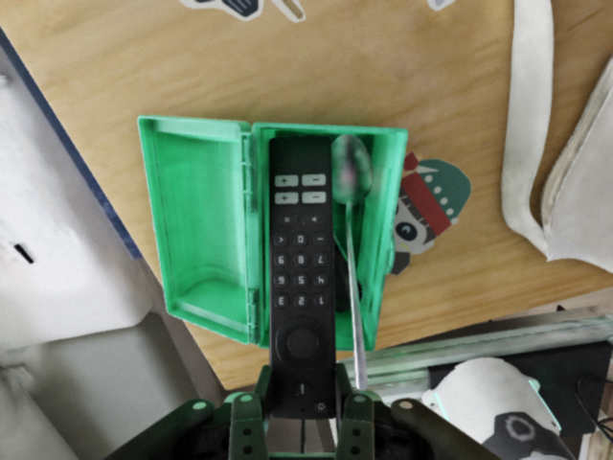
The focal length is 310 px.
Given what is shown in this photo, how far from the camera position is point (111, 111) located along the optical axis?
0.205m

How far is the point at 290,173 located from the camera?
18.0 cm

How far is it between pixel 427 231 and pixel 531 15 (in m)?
0.139

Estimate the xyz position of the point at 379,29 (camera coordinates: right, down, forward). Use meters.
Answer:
(0.044, -0.120, 0.187)

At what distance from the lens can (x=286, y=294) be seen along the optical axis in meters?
0.174

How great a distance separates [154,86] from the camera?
0.655 feet

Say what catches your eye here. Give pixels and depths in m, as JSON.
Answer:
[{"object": "tote bag", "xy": [563, 203], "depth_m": 0.206}, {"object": "teaspoon", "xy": [354, 175], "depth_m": 0.213}, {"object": "black remote", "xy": [304, 379], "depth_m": 0.169}]

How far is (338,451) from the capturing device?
0.316 ft

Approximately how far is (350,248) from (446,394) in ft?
1.420

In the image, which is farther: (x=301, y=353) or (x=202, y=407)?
(x=301, y=353)

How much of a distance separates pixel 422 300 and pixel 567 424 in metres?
0.546

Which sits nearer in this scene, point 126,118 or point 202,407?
point 202,407

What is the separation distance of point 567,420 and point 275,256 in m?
0.682

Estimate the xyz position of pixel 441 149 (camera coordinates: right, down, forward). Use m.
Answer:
(0.092, -0.055, 0.214)

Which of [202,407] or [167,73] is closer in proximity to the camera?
[202,407]

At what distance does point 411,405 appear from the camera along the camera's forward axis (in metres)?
0.127

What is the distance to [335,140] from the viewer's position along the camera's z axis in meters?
0.204

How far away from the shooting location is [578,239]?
21.9 centimetres
